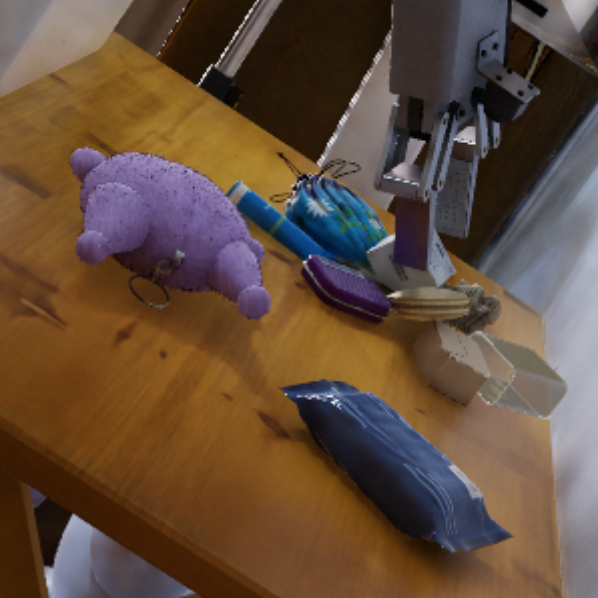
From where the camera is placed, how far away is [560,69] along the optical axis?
1.620m

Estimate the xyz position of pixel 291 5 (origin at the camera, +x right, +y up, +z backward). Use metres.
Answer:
(-0.008, 0.343, -1.645)

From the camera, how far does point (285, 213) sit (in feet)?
3.100

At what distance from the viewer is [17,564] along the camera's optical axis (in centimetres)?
117.6

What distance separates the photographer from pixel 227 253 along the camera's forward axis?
2.327 ft

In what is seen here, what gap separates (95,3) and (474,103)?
0.256 meters

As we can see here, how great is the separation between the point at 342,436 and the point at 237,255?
113 mm

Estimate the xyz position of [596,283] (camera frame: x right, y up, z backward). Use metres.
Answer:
(0.226, 0.011, -1.066)

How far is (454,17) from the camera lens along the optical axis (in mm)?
798

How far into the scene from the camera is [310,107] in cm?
167.4

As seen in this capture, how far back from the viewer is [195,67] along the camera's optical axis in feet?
5.515

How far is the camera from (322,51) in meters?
1.654
